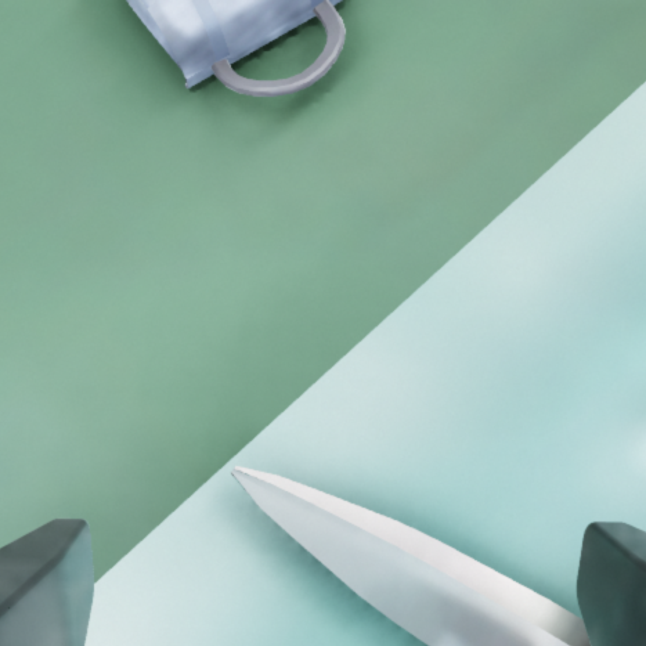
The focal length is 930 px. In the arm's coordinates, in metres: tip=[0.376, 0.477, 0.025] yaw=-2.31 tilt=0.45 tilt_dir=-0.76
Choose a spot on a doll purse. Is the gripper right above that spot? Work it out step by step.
Doll purse: pixel (208, 39)
Spot straight below the gripper: (304, 538)
Offset right in the picture ≈ -0.020 m
Offset up in the picture ≈ 0.102 m
Picture right, in the arm's axes = (cos(yaw), sin(yaw)) = (cos(-2.31), sin(-2.31)) = (-0.674, -0.739)
Picture up, in the arm's axes = (-sin(yaw), cos(yaw)) = (0.739, -0.674)
Move = offset right · picture right + offset up · picture up = -0.020 · (-0.674, -0.739) + 0.102 · (0.739, -0.674) = (0.089, -0.054) m
Goal = tip + move = (0.376, 0.477) + (0.089, -0.054) = (0.465, 0.423) m
Length of the move = √(0.089² + (-0.054)²) = 0.104 m
Lined up (within 0.02 m)? 0.104 ≥ 0.02, so no
